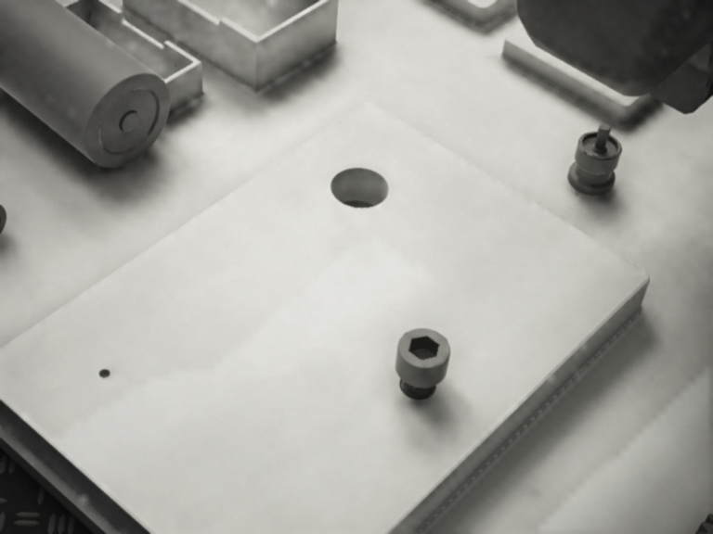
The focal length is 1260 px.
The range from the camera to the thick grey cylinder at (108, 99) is 36.2 cm.
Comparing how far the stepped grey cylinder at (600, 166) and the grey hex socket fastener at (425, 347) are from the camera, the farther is the stepped grey cylinder.
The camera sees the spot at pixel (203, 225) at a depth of 35.0 cm.
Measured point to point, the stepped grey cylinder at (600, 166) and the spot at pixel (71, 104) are 15.8 cm apart.
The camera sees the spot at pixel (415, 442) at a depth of 30.5 cm.
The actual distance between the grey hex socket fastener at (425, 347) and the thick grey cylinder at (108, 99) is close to 12.2 cm.
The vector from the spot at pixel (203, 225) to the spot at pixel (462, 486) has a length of 10.3 cm.
